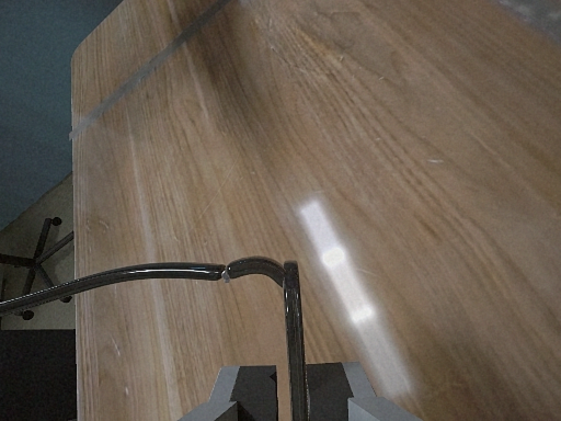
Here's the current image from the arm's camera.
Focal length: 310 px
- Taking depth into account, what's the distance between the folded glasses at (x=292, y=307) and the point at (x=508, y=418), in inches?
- 6.1 inches
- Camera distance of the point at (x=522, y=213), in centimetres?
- 17.1 centimetres
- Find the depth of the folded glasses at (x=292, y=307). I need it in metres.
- 0.068 metres
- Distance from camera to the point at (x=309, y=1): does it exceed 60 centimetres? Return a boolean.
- False
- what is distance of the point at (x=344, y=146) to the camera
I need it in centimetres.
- 23.6 centimetres
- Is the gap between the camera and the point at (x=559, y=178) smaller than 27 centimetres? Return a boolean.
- True
